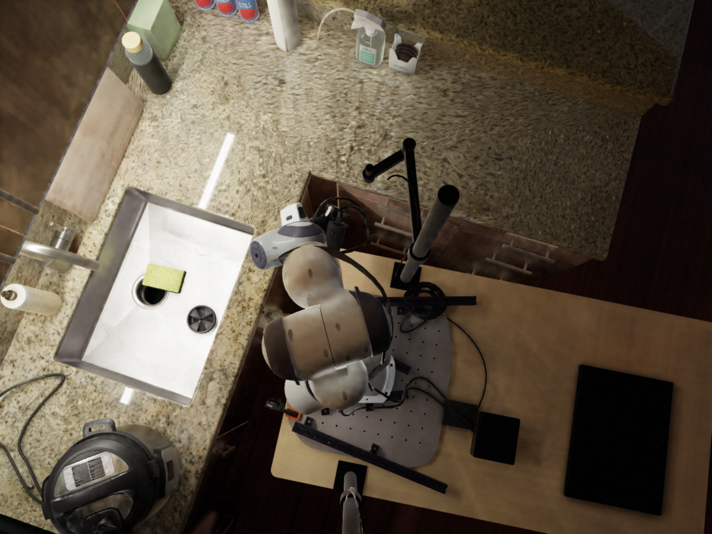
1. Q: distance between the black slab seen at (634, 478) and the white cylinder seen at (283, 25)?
Around 1.60 m.
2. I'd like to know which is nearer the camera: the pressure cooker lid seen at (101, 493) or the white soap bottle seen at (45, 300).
The pressure cooker lid.
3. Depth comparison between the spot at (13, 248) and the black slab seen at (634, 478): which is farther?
The black slab seen at (634, 478).
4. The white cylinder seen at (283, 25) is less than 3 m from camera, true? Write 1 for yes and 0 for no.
1
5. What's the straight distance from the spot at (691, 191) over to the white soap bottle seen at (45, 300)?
Around 2.62 m.
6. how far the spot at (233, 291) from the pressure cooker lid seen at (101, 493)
Around 0.58 m.
